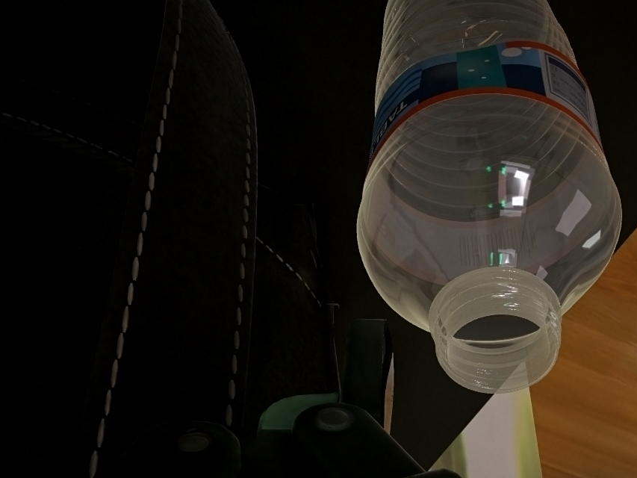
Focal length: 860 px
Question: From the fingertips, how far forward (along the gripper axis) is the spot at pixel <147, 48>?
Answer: 204 mm

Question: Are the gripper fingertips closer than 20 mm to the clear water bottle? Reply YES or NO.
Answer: NO

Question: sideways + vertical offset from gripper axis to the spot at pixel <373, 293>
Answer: 38 mm left / 80 mm down

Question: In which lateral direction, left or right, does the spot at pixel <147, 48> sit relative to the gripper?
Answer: left

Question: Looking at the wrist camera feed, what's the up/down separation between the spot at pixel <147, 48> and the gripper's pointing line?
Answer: 43 mm up

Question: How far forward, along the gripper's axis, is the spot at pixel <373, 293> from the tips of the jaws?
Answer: 246 mm

